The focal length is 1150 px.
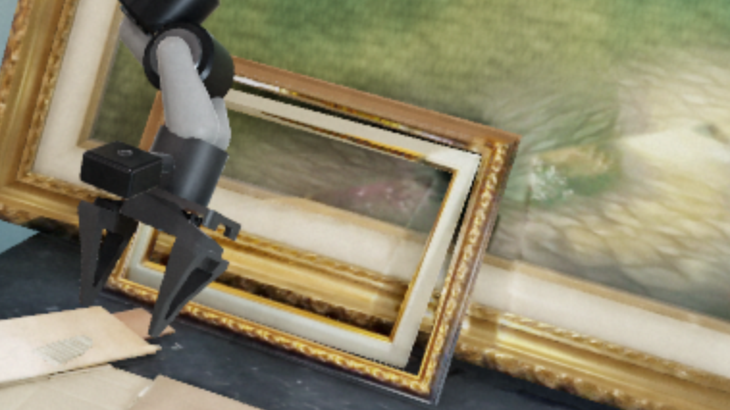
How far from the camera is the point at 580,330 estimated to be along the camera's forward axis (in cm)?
123.5

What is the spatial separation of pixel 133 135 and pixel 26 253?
178 mm

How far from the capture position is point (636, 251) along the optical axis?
48.08 inches

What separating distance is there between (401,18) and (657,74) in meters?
0.264

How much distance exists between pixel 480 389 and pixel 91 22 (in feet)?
1.909

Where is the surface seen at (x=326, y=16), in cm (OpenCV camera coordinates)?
(-4.1, -20.1, 122.2)

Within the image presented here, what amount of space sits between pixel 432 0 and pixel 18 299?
52.3 centimetres

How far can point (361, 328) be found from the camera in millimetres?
1181

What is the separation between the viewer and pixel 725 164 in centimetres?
119.4

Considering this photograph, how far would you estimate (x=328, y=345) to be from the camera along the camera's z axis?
3.851 feet

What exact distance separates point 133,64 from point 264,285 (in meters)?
0.287

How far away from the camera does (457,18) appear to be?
3.950 ft

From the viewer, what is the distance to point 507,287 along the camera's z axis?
1.238 m

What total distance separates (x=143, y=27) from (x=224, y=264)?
192 mm

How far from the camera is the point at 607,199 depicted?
1.216 meters

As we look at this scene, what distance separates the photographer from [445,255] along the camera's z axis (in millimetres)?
1241

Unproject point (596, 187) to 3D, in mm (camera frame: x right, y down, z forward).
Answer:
(238, -18, 1215)

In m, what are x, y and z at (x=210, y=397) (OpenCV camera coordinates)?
(-0.140, 0.175, 1.033)
